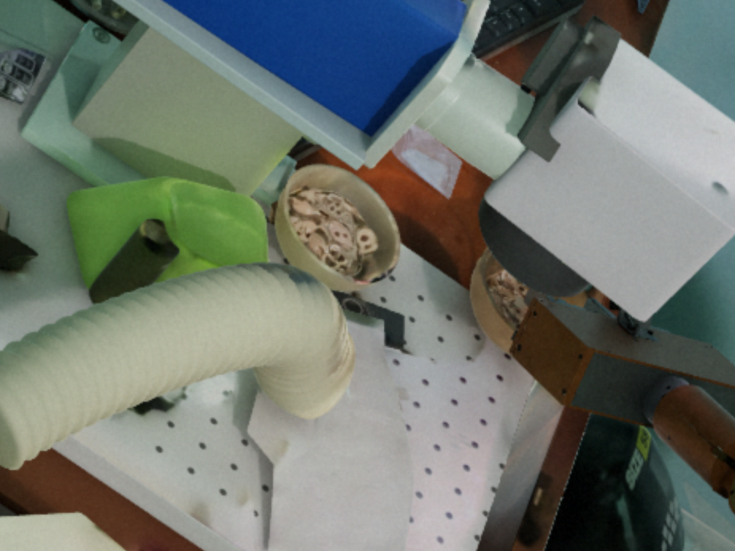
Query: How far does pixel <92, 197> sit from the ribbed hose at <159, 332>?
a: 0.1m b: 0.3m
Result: b: 0.3m
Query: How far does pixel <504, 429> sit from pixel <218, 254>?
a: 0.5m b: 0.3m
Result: b: 0.3m
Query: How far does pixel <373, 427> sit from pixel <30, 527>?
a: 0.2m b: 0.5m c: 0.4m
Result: c: 0.4m
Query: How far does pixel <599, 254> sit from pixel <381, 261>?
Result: 0.3m
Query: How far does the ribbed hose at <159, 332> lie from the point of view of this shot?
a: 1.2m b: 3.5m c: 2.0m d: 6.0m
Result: c: 2.0m
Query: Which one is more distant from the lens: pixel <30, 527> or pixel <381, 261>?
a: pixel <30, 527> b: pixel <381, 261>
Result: b: pixel <381, 261>
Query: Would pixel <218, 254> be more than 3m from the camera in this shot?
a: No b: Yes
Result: a: No
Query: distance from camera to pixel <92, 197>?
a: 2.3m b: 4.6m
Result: a: 2.3m
